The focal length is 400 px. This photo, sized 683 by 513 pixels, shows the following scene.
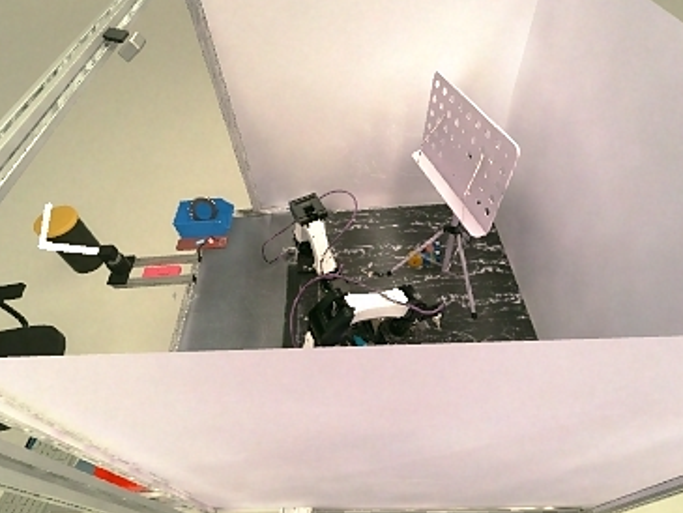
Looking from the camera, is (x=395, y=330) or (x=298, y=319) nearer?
(x=395, y=330)

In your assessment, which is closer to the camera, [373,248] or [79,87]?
[79,87]

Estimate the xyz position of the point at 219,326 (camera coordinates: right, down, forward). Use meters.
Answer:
(-0.448, 0.261, 1.452)

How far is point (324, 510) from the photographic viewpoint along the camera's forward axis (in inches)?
43.14

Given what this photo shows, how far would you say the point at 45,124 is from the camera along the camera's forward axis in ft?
1.821

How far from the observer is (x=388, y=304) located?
1.015 m

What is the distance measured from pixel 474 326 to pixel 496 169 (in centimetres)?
61.9

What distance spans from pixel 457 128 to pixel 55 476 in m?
1.105

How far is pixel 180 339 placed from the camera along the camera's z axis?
142.6 cm

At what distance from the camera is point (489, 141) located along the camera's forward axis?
97.2cm

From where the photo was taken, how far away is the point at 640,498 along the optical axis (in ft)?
3.058

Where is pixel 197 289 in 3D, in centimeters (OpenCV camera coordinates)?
(-57.5, 13.3, 157.2)

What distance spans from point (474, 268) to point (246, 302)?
0.881 m

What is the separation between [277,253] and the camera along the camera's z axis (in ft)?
5.468

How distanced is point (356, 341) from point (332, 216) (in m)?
0.639

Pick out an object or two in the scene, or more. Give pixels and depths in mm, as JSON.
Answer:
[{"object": "pale music stand", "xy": [459, 167], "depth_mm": 1125}, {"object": "blue parts bin", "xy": [189, 225], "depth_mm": 1694}]

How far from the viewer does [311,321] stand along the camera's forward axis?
999mm

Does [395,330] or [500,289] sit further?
[500,289]
